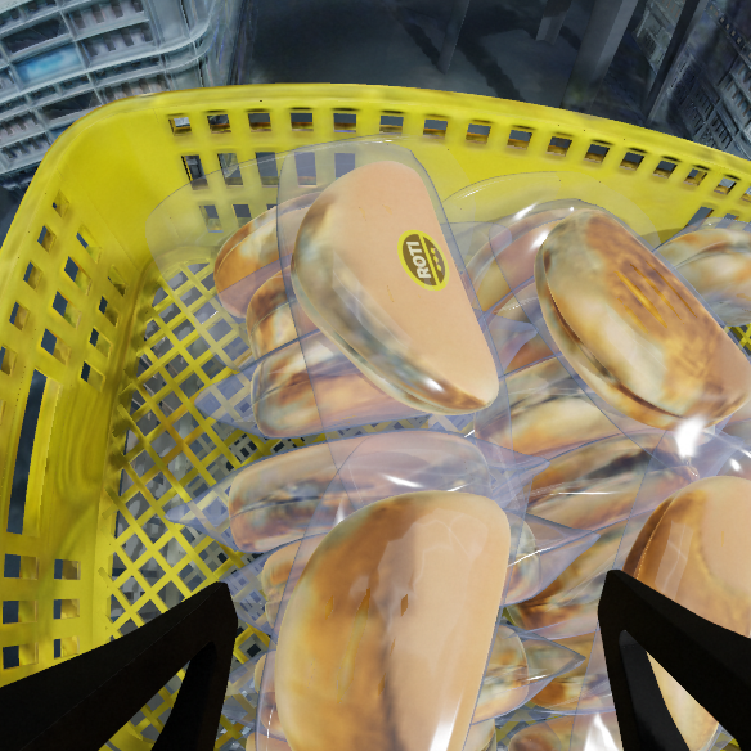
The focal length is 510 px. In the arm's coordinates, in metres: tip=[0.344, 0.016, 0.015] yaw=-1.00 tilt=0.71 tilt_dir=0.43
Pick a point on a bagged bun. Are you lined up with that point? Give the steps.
Bagged bun: at (367, 662)
Spot straight below the gripper: (396, 590)
Error right in the picture ≈ -0.011 m
Error up in the picture ≈ -0.027 m
Picture right, in the arm's axes = (cos(yaw), sin(yaw)) = (cos(-1.00), sin(-1.00)) = (0.540, -0.841)
Picture up, in the arm's axes = (-sin(yaw), cos(yaw)) = (0.841, 0.540)
Move = error right × picture right + error up × picture up = -0.011 × (0.540, -0.841) + (-0.027) × (0.841, 0.540) = (-0.029, -0.005) m
New position = tip + move = (0.344, 0.016) + (-0.029, -0.005) = (0.315, 0.011) m
Length of the move = √((-0.029)² + (-0.005)²) = 0.029 m
Lined up (within 0.02 m)? 0.029 ≥ 0.02, so no
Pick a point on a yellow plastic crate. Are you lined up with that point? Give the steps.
Yellow plastic crate: at (66, 522)
Spot straight below the gripper: (396, 590)
Error right in the picture ≈ -0.199 m
Error up in the picture ≈ 0.022 m
Picture right, in the arm's axes = (cos(yaw), sin(yaw)) = (cos(-1.00), sin(-1.00)) = (0.540, -0.841)
Picture up, in the arm's axes = (-sin(yaw), cos(yaw)) = (0.841, 0.540)
Move = error right × picture right + error up × picture up = -0.199 × (0.540, -0.841) + 0.022 × (0.841, 0.540) = (-0.089, 0.179) m
New position = tip + move = (0.344, 0.016) + (-0.089, 0.179) = (0.255, 0.195) m
Length of the move = √((-0.089)² + 0.179²) = 0.200 m
Lined up (within 0.02 m)? 0.200 ≥ 0.02, so no
